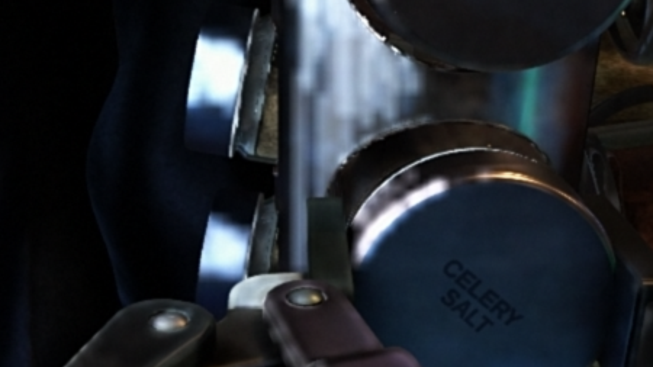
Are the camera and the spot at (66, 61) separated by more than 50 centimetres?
no
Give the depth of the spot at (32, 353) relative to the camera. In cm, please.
about 27.2 centimetres
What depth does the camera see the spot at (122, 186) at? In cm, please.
about 34.7 centimetres
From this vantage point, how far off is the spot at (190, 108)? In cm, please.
about 24.6 centimetres
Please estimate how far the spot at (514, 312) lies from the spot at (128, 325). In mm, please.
about 63 millimetres
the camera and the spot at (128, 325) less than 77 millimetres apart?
no
